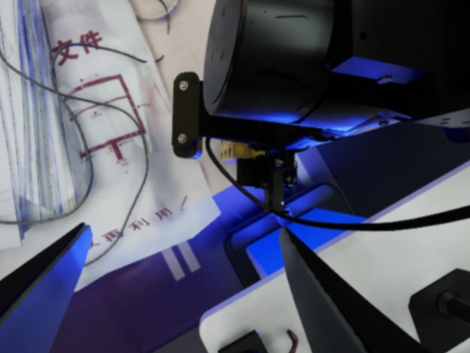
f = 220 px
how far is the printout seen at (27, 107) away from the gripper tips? ~11.4 inches
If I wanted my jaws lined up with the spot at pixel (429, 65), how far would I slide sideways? 3.5 inches to the right
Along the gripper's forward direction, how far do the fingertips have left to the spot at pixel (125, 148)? ~8.1 inches
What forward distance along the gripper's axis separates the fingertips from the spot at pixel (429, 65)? ~0.4 inches
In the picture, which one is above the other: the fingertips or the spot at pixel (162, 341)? the fingertips
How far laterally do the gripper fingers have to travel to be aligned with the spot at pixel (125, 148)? 3.9 inches to the left
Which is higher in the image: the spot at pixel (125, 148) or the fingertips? the spot at pixel (125, 148)
